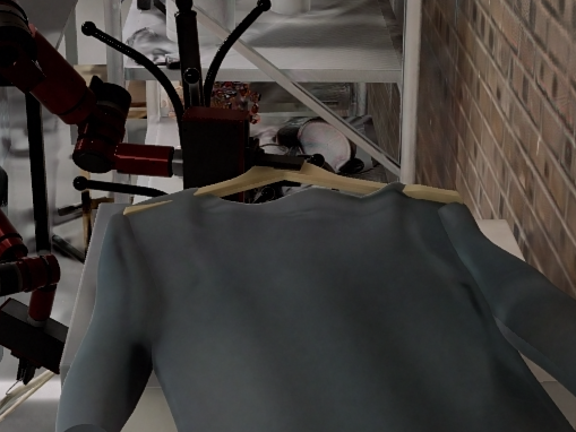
Relative to the camera, the hanging blue-grey garment at pixel (355,316) sits at a depth of 5 ft.
In camera coordinates, the empty pale hanger at pixel (43,380) has a depth of 9 ft.
Measured point to point, the black coat rack at pixel (185,16) and point (389,361) are 3 ft apart.
The black coat rack at pixel (185,16) is at a depth of 7 ft.
The distance from the camera to point (209,293) is 5 ft.
